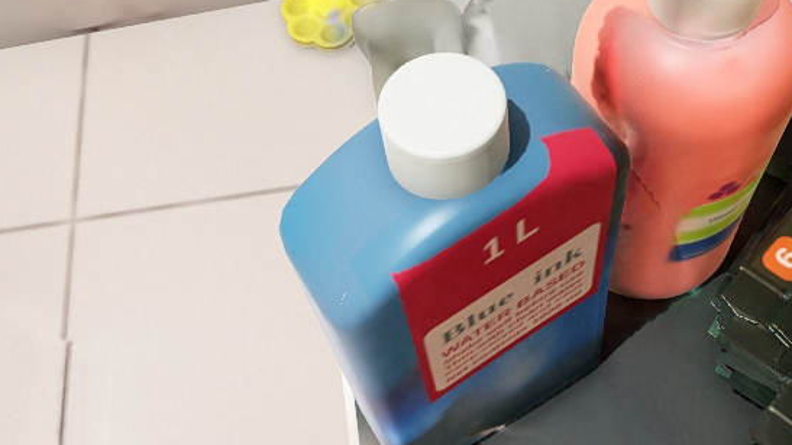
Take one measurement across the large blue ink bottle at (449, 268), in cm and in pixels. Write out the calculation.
Actual size ≈ 10.0 cm
Endpoints: (323, 329), (628, 182)
Apparent size = √((628 - 323)² + (329 - 182)²) = 339 px
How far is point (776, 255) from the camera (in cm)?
39.8
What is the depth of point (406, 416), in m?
0.33
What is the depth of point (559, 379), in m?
0.40
